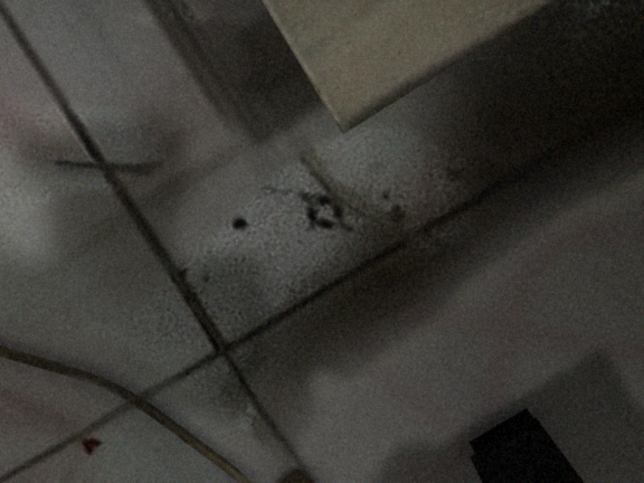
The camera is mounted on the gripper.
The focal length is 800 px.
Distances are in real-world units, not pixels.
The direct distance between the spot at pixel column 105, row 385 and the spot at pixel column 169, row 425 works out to 41 mm.
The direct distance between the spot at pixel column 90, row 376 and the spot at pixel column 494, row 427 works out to 226 mm.
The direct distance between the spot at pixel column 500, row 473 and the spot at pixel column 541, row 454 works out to 23 mm.
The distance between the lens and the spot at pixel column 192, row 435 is 439 mm.
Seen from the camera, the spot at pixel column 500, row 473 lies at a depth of 407 mm.
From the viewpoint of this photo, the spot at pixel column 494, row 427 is 452 mm away.
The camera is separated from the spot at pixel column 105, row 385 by 430 mm.
